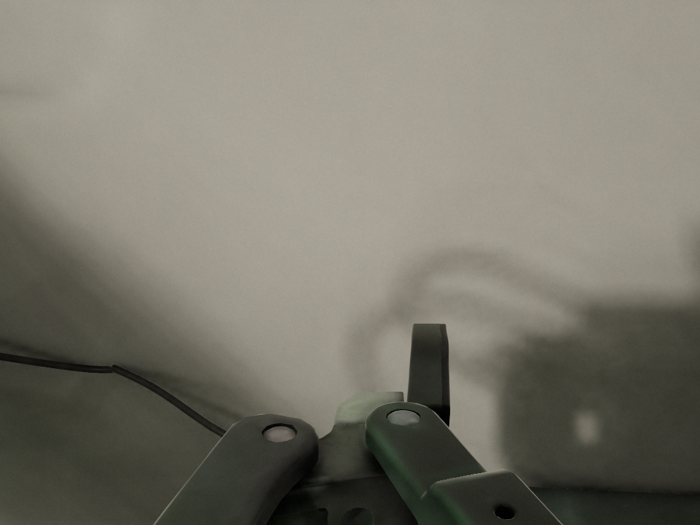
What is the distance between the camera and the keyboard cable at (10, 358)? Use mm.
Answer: 293 millimetres.
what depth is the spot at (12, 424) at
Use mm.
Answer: 328 millimetres.
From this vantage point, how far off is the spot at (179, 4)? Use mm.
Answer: 221 millimetres.
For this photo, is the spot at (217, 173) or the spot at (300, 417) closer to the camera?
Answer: The spot at (217, 173).
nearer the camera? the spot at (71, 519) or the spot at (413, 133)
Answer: The spot at (413, 133).
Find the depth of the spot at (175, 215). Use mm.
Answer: 262 millimetres.
